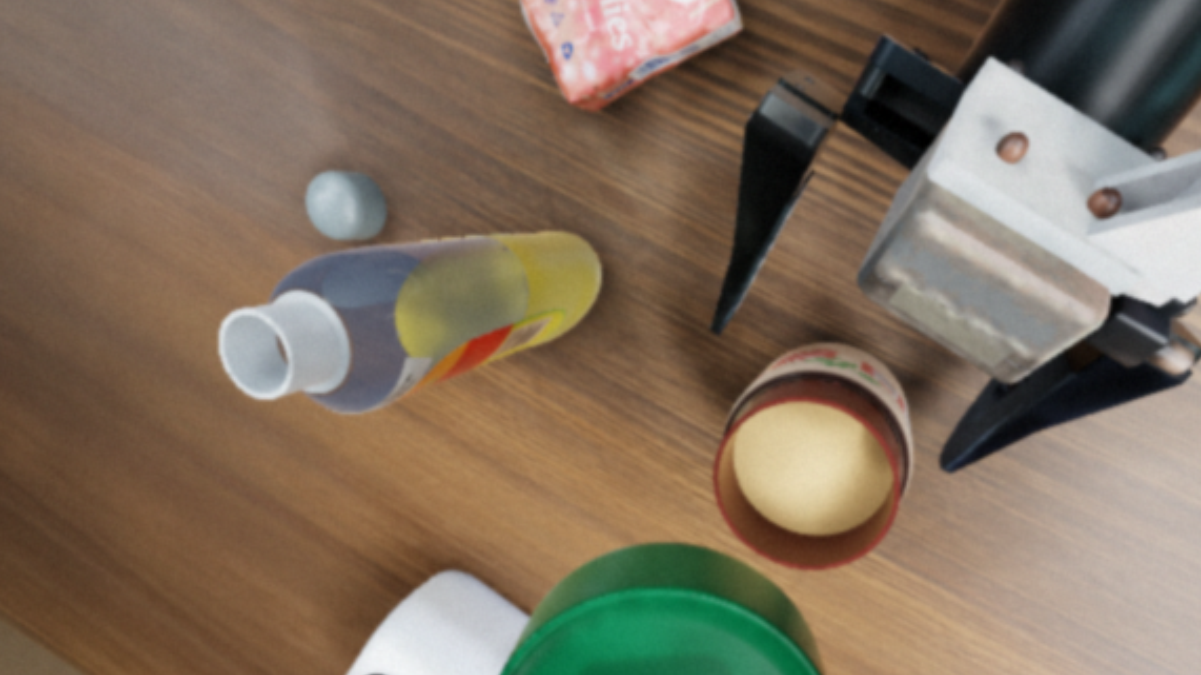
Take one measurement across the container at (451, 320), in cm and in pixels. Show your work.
Real size ≈ 4.5 cm
Opposite edges: (388, 244), (435, 384)
Size in the image = √((435 - 388)² + (384 - 244)²) = 148 px
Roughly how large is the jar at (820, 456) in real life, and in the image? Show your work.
Real size ≈ 6.6 cm
Opposite edges: (725, 425), (908, 486)
Size in the image = √((908 - 725)² + (486 - 425)²) = 193 px
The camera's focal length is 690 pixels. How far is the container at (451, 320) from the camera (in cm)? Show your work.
Distance from the camera = focal length · real size / size in the image = 690 · 4.5 / 148 = 21.0 cm
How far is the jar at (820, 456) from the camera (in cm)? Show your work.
Distance from the camera = focal length · real size / size in the image = 690 · 6.6 / 193 = 23.6 cm
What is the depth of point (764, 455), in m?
0.246
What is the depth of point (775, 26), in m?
0.260
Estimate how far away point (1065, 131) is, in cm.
13.9
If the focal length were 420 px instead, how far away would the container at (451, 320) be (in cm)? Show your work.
Distance from the camera = focal length · real size / size in the image = 420 · 4.5 / 148 = 12.8 cm
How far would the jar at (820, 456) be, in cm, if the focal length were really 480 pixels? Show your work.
Distance from the camera = focal length · real size / size in the image = 480 · 6.6 / 193 = 16.4 cm
